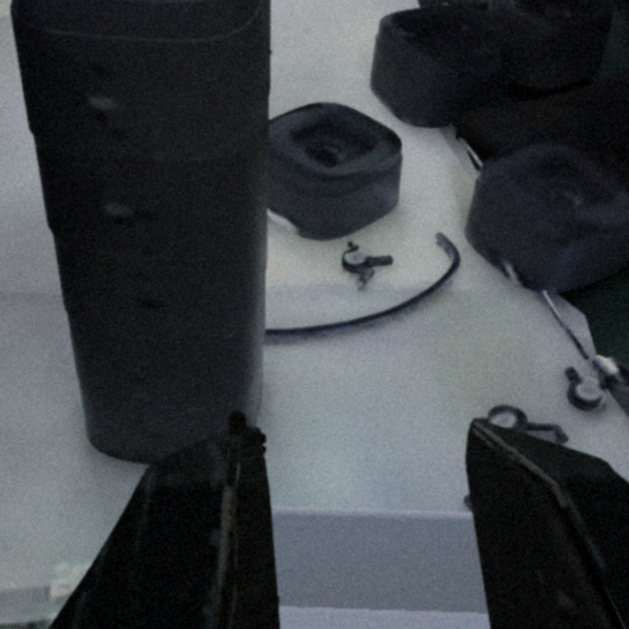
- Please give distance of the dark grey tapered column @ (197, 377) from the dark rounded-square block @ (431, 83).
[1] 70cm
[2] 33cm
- [2]
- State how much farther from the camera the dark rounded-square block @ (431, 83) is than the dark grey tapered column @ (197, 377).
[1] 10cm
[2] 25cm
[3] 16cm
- [2]
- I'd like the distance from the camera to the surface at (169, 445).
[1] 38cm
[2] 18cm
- [1]
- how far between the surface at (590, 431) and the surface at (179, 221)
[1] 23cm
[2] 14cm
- [1]
